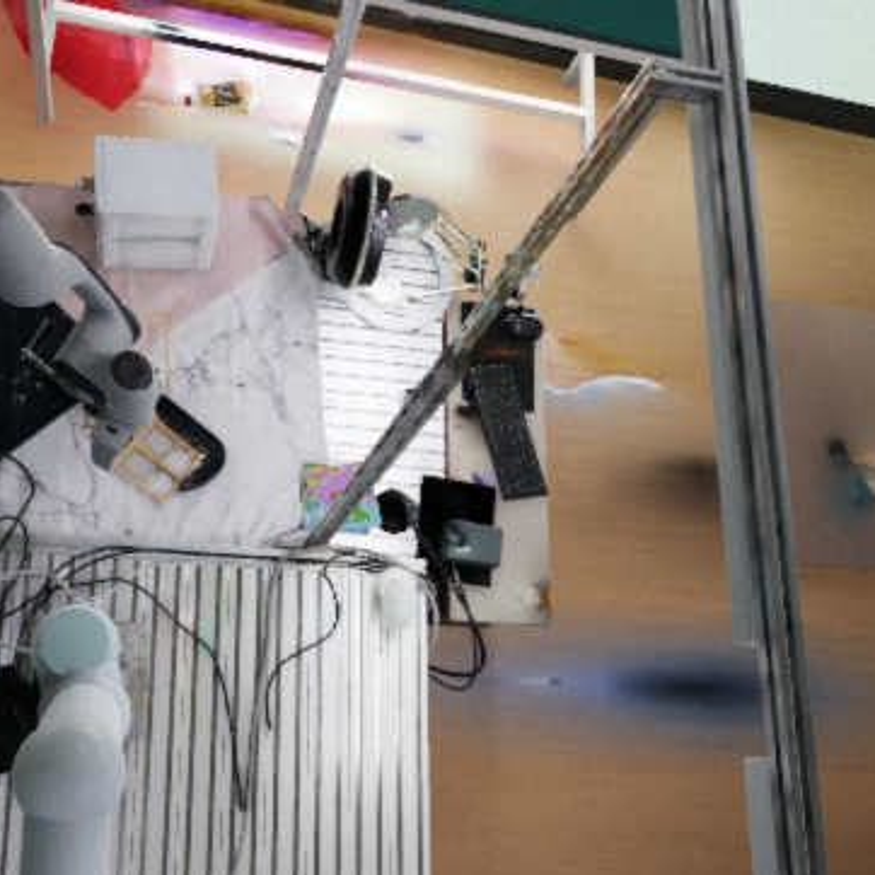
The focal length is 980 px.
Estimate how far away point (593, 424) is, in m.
3.10
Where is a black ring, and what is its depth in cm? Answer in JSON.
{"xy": [361, 187], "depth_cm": 195.2}
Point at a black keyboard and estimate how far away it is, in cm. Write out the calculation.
Location: (508, 455)
Edges: (487, 367), (526, 497)
Size in the image = √((526 - 487)² + (497 - 367)²) = 136 px
True size ≈ 30.8 cm
Depth = focal length · true size / size in the image = 980 · 30.8 / 136 = 221.9 cm
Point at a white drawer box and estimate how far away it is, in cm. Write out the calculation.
Location: (155, 221)
Edges: (145, 268), (149, 138)
Size in the image = √((149 - 145)² + (268 - 138)²) = 130 px
True size ≈ 26.2 cm
Depth = focal length · true size / size in the image = 980 · 26.2 / 130 = 197.5 cm
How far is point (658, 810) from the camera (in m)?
2.84
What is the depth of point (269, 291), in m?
2.14
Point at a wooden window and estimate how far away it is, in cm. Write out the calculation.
Location: (138, 460)
Edges: (137, 485), (178, 436)
Size in the image = √((178 - 137)² + (485 - 436)²) = 64 px
True size ≈ 13.4 cm
Depth = focal length · true size / size in the image = 980 · 13.4 / 64 = 205.2 cm
